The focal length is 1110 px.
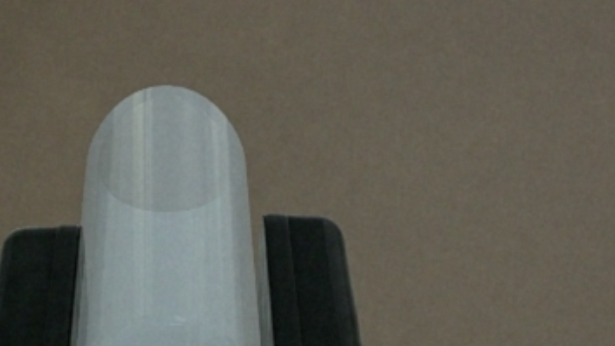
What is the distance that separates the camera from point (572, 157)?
0.343 meters

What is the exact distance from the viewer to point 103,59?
34.7 cm

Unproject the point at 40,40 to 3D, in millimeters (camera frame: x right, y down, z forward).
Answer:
(-85, -42, 348)

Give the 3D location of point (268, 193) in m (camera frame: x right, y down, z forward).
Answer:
(-0.012, 0.006, 0.328)

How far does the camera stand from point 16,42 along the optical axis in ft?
1.139

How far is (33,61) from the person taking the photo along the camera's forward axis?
0.344 metres

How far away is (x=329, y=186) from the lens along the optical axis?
331 millimetres

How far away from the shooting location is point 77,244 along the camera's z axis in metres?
0.084

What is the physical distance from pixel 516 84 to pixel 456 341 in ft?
0.290

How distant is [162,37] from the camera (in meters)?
0.353

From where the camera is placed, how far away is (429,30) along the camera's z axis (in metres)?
0.362

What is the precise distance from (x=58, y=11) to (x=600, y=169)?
0.174 m

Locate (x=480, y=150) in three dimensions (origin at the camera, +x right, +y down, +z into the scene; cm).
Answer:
(5.1, -0.7, 34.2)

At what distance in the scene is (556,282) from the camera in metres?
0.322
